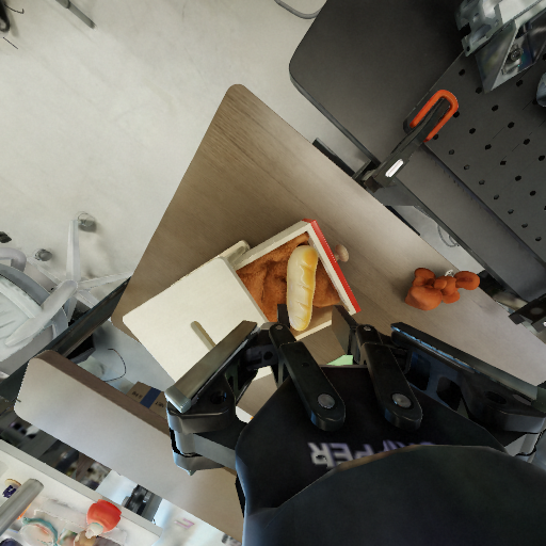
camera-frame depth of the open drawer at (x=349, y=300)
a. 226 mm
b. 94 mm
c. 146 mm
a.

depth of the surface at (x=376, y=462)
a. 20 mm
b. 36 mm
b.

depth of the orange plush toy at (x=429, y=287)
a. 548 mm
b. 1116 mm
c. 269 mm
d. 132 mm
c.

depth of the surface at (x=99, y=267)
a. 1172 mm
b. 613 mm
a.

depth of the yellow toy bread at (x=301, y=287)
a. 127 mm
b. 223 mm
b.

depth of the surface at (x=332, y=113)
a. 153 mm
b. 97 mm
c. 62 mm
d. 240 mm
d.

